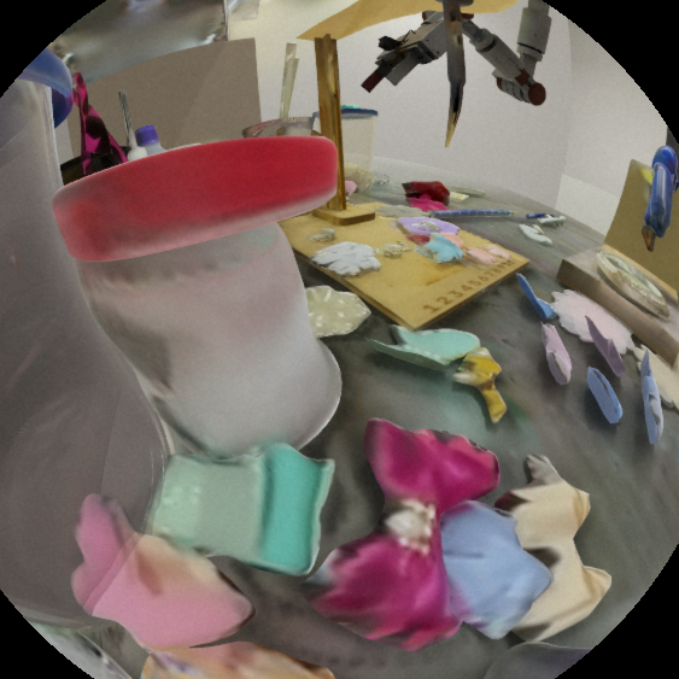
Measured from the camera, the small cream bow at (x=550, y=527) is 4.1 centimetres away.
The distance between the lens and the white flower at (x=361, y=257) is 13.8 centimetres.
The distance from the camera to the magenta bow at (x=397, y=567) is 3.8 centimetres.
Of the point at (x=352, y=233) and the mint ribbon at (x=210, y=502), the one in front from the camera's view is the mint ribbon at (x=210, y=502).
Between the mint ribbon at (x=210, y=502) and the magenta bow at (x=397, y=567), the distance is 3.9 centimetres.
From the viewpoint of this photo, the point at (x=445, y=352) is 9.2 centimetres away.
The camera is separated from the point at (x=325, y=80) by 14.2 centimetres.
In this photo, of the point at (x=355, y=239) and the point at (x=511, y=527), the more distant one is the point at (x=355, y=239).
